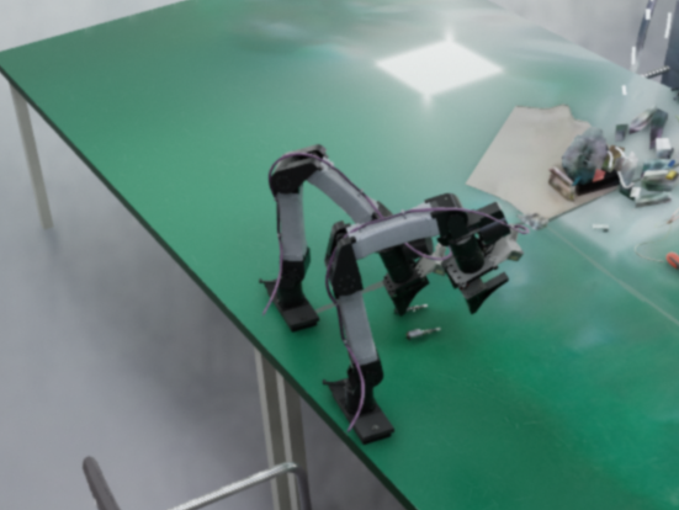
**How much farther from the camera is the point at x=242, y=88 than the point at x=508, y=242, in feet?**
The point at x=242, y=88 is farther by 5.3 feet.

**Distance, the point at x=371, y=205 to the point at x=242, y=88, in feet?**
Roughly 4.8 feet.

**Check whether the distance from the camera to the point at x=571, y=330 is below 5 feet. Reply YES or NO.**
NO

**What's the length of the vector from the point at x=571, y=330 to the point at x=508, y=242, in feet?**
Somewhere around 1.5 feet.

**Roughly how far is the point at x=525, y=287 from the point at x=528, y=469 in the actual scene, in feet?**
Best guess: 2.2 feet.

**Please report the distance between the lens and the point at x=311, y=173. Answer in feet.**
Close to 9.9 feet.

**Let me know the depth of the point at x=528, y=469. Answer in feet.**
9.0 feet from the camera.

